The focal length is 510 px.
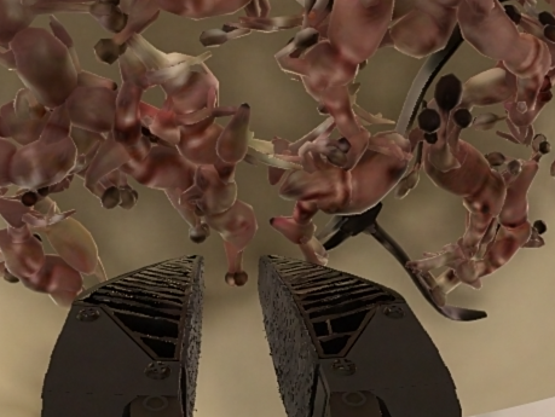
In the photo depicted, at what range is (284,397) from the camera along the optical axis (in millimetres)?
114

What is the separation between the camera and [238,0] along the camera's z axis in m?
0.102

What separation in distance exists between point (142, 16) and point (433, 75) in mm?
71

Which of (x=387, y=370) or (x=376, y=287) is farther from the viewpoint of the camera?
(x=376, y=287)

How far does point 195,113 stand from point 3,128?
0.049 m

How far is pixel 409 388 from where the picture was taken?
8.1 centimetres

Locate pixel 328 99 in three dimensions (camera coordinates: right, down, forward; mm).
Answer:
(12, -25, 116)

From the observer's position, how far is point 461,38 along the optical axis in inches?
4.57

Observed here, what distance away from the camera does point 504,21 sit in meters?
0.105

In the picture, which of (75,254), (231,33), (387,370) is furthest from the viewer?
(75,254)

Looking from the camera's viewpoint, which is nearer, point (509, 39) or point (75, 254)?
point (509, 39)

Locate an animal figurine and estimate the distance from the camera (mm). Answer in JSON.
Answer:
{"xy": [230, 151], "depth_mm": 117}

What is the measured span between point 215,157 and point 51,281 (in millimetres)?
60

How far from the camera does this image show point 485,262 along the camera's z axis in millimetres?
154

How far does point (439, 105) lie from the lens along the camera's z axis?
122mm

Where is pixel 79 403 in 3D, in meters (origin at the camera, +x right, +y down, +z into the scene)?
(-0.030, 0.031, 0.072)

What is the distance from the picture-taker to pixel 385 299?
11.5 cm
